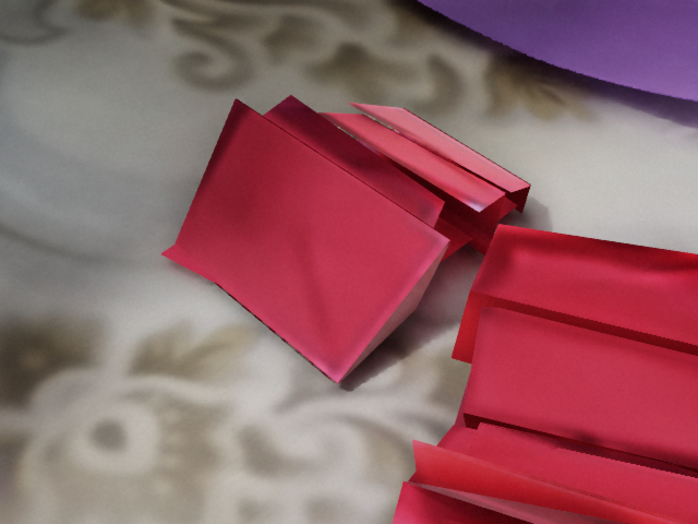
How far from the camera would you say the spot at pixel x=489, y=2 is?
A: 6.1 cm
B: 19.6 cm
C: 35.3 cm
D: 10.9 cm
C
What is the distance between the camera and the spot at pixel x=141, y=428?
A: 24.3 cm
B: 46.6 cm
A
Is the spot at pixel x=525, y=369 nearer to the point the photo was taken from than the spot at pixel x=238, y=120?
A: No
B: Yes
B
